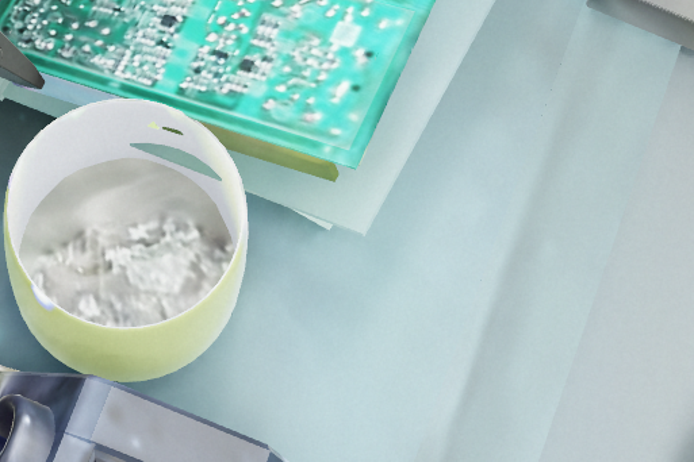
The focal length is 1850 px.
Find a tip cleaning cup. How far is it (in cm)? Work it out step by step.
Pixel: (134, 285)
Endpoints: (125, 98), (125, 382)
Size in pixels = 382 - 98 = 284 px
True size ~ 11.5 cm
Distance = focal length * true size / size in pixels = 1850 * 11.5 / 284 = 74.9 cm
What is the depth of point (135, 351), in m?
0.722
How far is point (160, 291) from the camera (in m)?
0.779
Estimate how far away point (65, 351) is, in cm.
74.1
